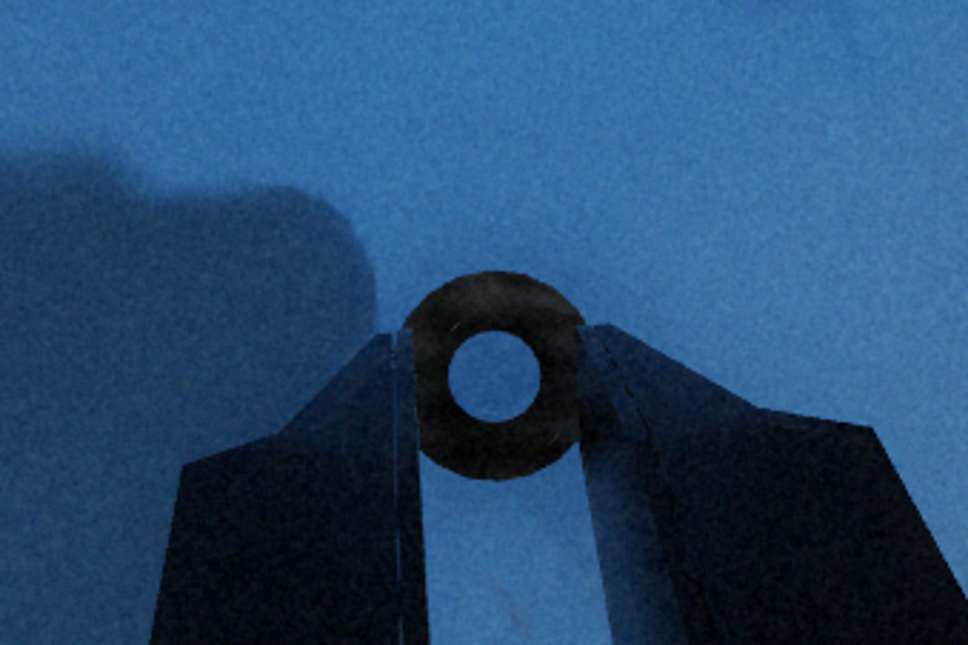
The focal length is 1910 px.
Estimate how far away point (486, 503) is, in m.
0.164
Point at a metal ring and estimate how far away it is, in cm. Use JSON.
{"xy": [498, 309], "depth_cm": 13.2}
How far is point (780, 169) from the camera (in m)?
0.163
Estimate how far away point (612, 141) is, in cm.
16.3
